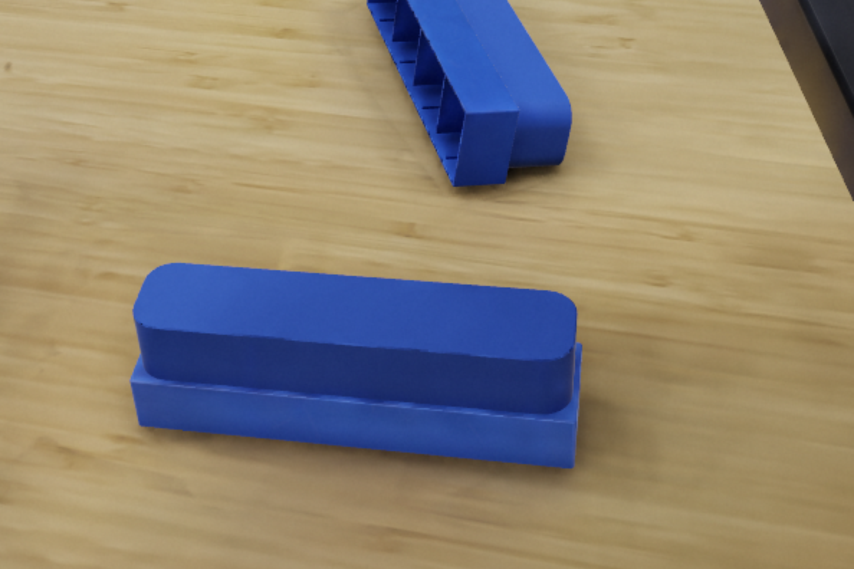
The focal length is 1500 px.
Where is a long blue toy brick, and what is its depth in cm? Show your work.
Position in the image: (440, 335)
Opposite edges: (139, 347), (580, 381)
Size in pixels = √((580 - 139)² + (381 - 347)²) = 442 px
Actual size ≈ 12.2 cm
Distance from the camera = focal length · actual size / size in pixels = 1500 · 12.2 / 442 = 41.4 cm
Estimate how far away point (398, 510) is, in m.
0.409
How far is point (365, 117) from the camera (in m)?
0.556
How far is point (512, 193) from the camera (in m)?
0.514
